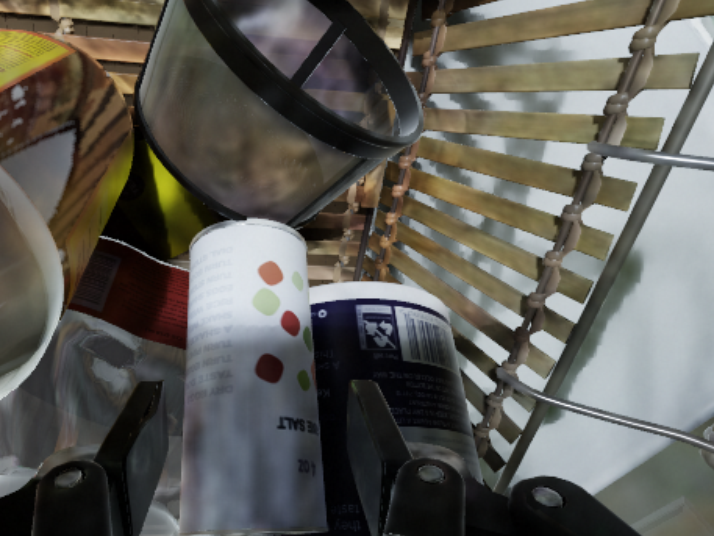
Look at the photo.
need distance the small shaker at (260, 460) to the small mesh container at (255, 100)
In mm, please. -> 90 mm.
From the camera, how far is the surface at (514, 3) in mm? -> 226 mm.
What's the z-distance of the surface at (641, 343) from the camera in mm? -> 347 mm.
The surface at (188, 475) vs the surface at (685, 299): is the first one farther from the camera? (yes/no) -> No.
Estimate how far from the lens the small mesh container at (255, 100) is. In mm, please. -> 127 mm.
